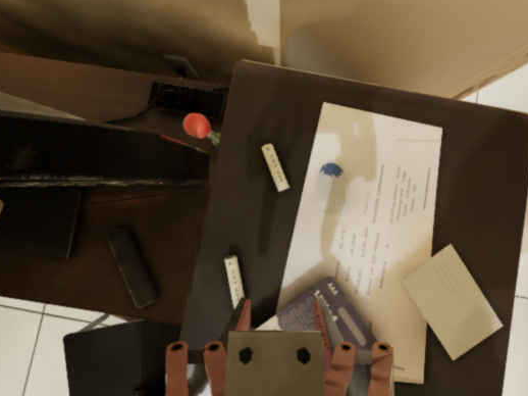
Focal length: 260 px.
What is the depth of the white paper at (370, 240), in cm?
23.2
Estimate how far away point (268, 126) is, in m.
0.24
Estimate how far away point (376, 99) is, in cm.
24.3
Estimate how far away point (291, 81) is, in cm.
24.4
